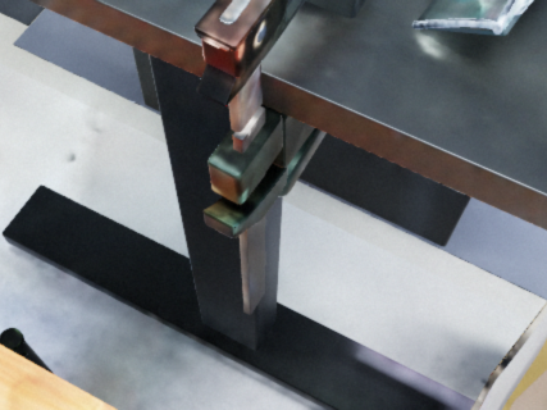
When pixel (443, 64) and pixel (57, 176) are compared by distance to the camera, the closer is pixel (443, 64).
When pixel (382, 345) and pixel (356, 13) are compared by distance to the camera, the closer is pixel (356, 13).
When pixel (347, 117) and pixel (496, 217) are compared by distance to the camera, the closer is pixel (347, 117).
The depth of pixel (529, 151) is 0.275 m.
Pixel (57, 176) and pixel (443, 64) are 0.870 m apart.
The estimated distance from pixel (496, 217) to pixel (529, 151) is 0.814 m.
